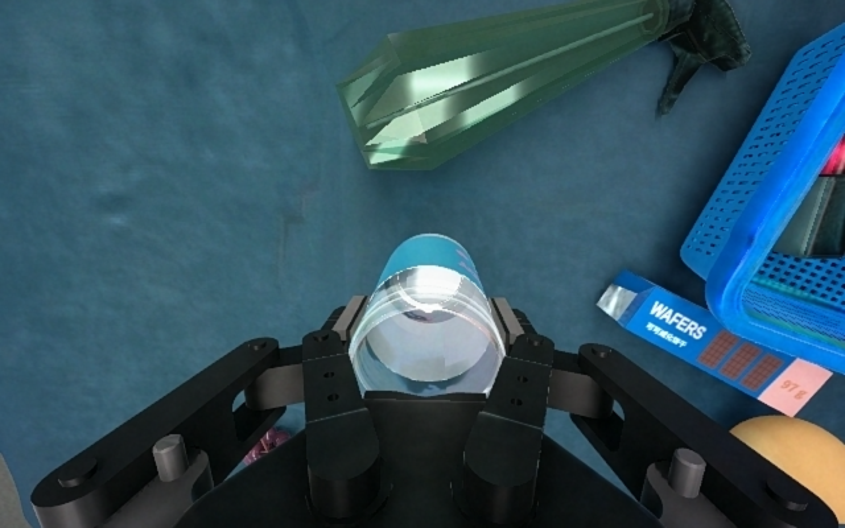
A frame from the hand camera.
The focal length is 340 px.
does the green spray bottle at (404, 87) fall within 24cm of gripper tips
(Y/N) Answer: Y
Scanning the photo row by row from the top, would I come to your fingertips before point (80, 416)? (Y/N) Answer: Y
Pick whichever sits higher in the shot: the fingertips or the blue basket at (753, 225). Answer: the blue basket at (753, 225)
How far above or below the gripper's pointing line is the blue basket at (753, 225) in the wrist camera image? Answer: up 2.9cm
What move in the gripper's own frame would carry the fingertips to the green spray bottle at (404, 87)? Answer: left 1.8cm, then up 11.6cm, then forward 10.7cm
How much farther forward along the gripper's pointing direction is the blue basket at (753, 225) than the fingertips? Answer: 8.9cm
